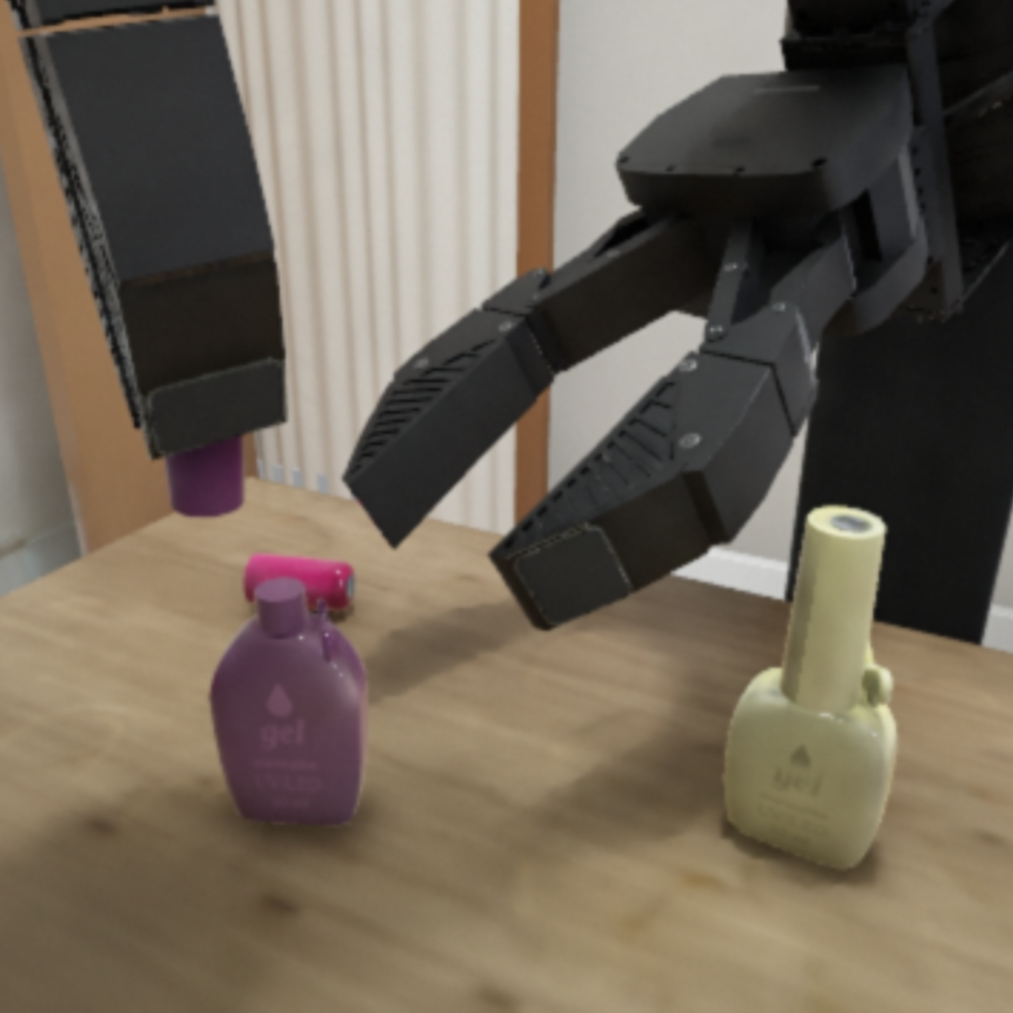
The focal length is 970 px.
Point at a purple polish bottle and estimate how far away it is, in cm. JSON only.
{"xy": [295, 706], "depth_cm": 22.7}
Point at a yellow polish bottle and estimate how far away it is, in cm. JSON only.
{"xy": [817, 806], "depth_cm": 22.2}
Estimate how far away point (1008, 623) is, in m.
1.581
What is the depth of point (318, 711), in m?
0.227
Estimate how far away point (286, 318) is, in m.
2.081
